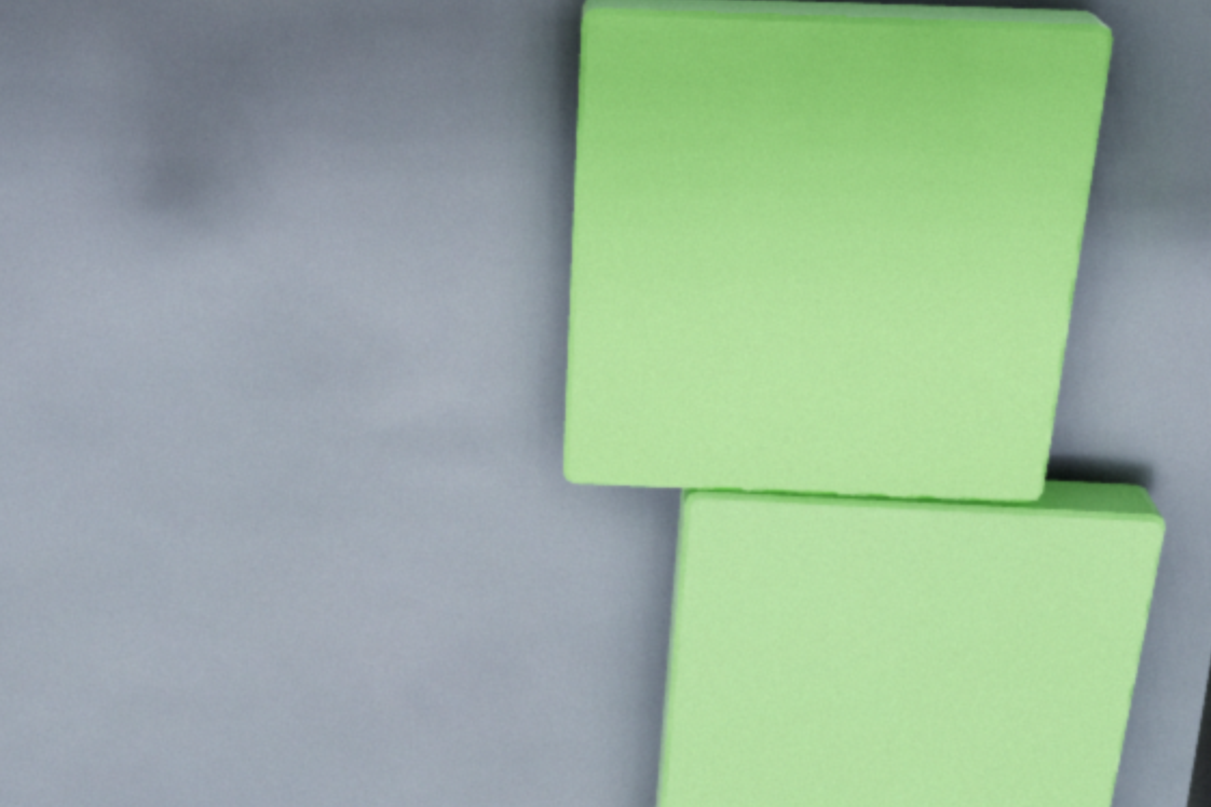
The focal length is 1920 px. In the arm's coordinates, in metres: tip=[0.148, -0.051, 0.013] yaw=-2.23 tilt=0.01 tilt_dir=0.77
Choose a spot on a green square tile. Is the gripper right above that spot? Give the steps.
Green square tile: at (771, 262)
Going straight down, the gripper lands at: (592, 303)
Gap right in the picture ~ 0.009 m
Gap up in the picture ~ 0.002 m
Picture right, in the arm's axes = (cos(yaw), sin(yaw)) = (cos(-2.23), sin(-2.23)) = (-0.612, -0.790)
Picture up, in the arm's axes = (-sin(yaw), cos(yaw)) = (0.790, -0.612)
Move = gap right * picture right + gap up * picture up = 0.009 * (-0.612, -0.790) + 0.002 * (0.790, -0.612) = (-0.004, -0.008) m
Target = tip + move = (0.148, -0.051) + (-0.004, -0.008) = (0.144, -0.059) m
Distance to move = sqrt((-0.004)**2 + (-0.008)**2) = 0.009 m
Lined up (within 0.02 m)? 0.009 < 0.02, so yes
